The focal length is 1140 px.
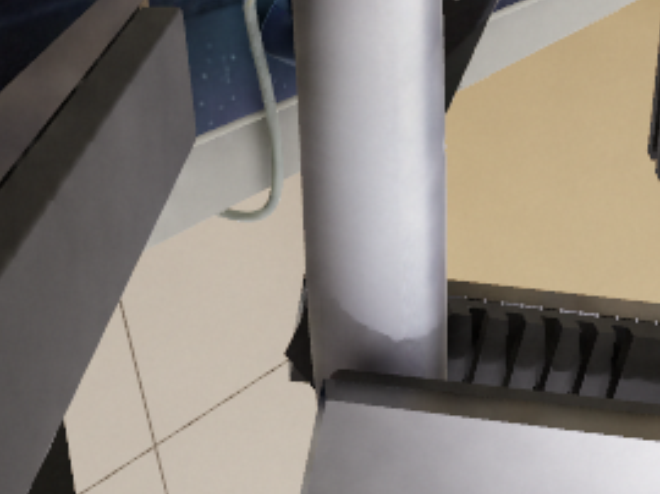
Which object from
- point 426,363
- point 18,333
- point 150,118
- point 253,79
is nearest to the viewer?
point 18,333

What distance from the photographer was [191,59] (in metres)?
0.378

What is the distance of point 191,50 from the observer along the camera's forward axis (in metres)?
0.377

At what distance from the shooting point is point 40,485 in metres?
0.925

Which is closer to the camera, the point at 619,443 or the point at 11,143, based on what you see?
the point at 11,143

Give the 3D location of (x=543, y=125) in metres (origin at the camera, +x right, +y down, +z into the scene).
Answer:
(0.246, -0.139, 1.300)

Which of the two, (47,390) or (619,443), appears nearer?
(47,390)

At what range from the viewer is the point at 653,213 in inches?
48.71

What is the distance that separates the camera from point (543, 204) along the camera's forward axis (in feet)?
4.424

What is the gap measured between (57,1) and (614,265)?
1.057m

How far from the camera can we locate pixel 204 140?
390 millimetres

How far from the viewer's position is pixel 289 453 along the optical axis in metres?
1.665

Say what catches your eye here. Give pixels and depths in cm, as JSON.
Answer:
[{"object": "long silver cylinder", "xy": [348, 201], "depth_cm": 9.6}]

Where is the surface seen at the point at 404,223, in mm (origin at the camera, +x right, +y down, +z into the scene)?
(6, -2, 96)

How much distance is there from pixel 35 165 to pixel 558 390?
0.071 m

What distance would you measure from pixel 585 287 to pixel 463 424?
4.243 feet

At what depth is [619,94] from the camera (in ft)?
3.958

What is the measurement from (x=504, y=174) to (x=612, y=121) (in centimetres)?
18.2
